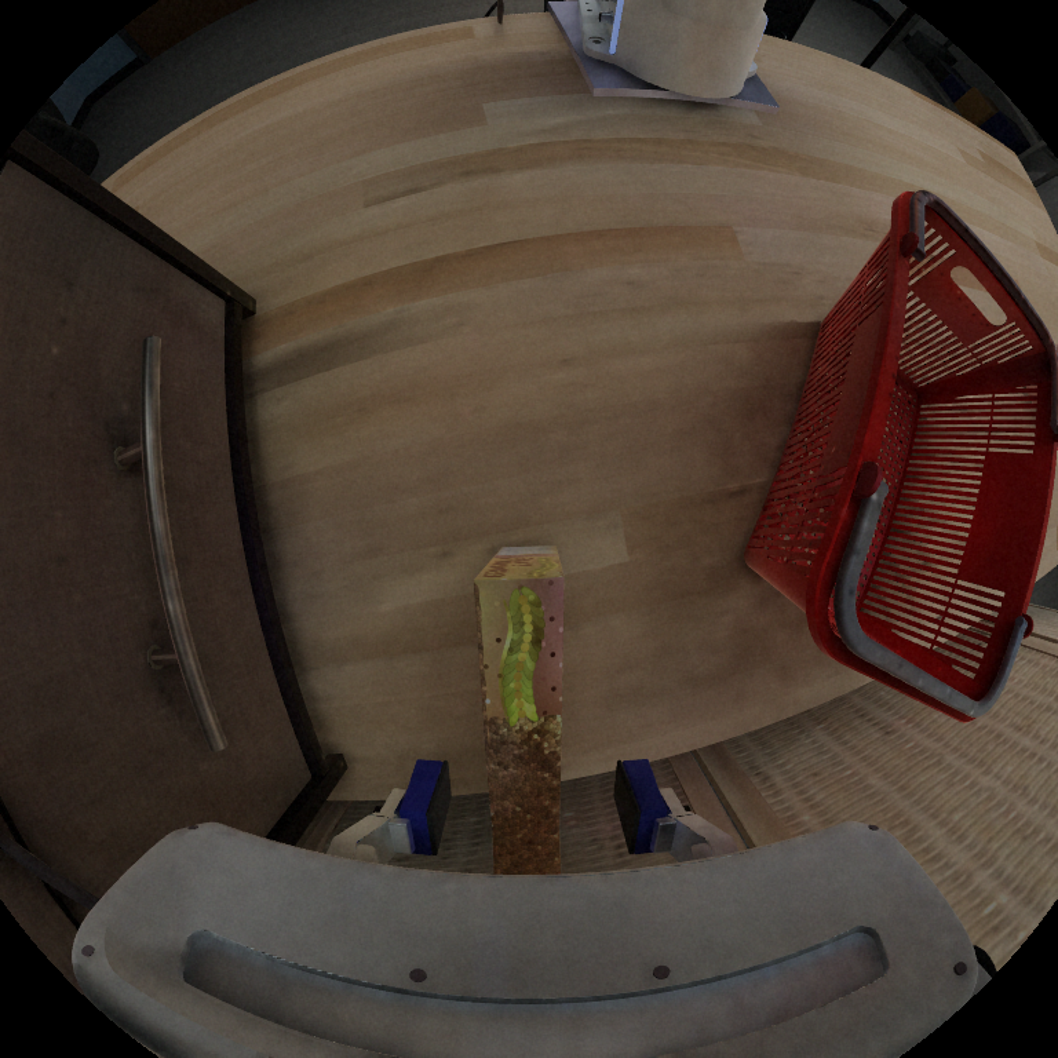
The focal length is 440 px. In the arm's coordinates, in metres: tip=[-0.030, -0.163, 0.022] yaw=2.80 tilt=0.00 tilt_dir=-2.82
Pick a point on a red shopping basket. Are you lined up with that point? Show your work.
Red shopping basket: at (856, 424)
Spot straight below the gripper: (532, 754)
Offset right in the picture ~ 0.159 m
Offset up in the picture ~ 0.145 m
Picture right, in the arm's axes = (cos(yaw), sin(yaw)) = (cos(2.80), sin(2.80)) = (-0.942, 0.335)
Picture up, in the arm's axes = (-sin(yaw), cos(yaw)) = (-0.335, -0.942)
Move = offset right * picture right + offset up * picture up = 0.159 * (-0.942, 0.335) + 0.145 * (-0.335, -0.942) = (-0.198, -0.083) m
New position = tip + move = (-0.030, -0.163) + (-0.198, -0.083) = (-0.228, -0.246) m
Distance to move = sqrt((-0.198)**2 + (-0.083)**2) = 0.215 m
Lined up (within 0.02 m)? 0.215 >= 0.02, so no
